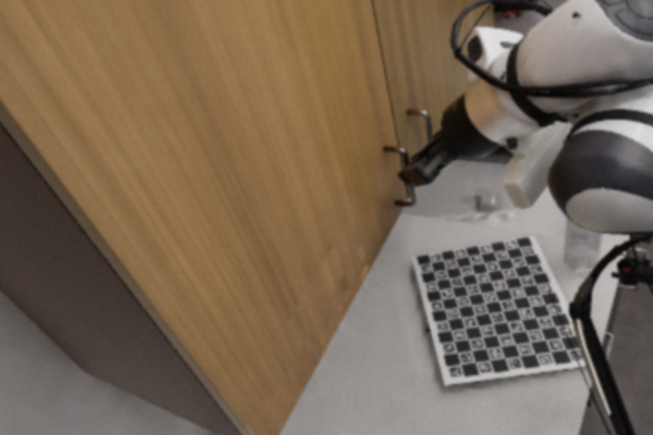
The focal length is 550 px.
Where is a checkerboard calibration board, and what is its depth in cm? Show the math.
Position in the image: (498, 299)
Edge pixels: (429, 324), (566, 300)
Size in the image = √((566 - 429)² + (324 - 300)²) = 139 px
Physical size ≈ 29.8 cm
Depth = focal length · physical size / size in the image = 550 · 29.8 / 139 = 117.9 cm
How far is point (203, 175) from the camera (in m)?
0.48
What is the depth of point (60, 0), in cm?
34.1
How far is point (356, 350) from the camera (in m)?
1.32
